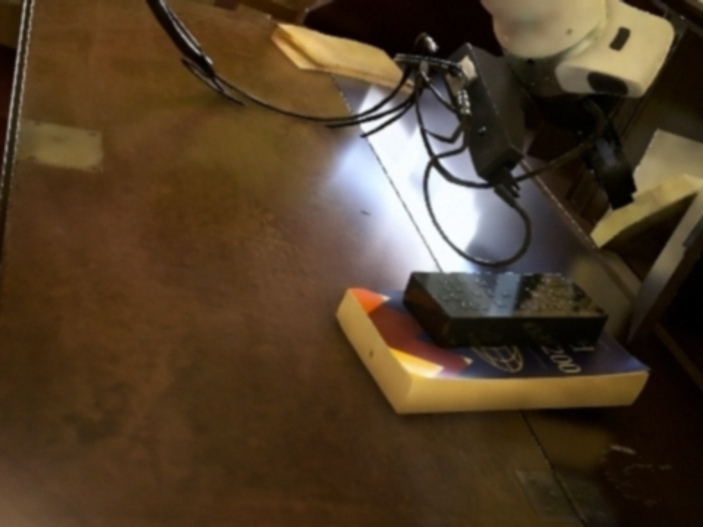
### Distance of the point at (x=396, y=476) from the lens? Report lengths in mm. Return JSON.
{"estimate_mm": 588}

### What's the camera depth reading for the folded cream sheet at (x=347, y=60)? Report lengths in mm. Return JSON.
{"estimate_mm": 1245}

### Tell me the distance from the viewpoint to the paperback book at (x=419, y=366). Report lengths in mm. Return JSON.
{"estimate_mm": 640}

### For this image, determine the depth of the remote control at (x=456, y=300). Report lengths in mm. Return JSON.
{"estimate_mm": 675}

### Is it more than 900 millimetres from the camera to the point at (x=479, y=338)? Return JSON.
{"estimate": false}

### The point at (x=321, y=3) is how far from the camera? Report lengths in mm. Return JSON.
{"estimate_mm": 1353}

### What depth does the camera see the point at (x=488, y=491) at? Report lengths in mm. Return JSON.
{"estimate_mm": 599}

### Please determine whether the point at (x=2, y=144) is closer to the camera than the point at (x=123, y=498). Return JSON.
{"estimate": false}

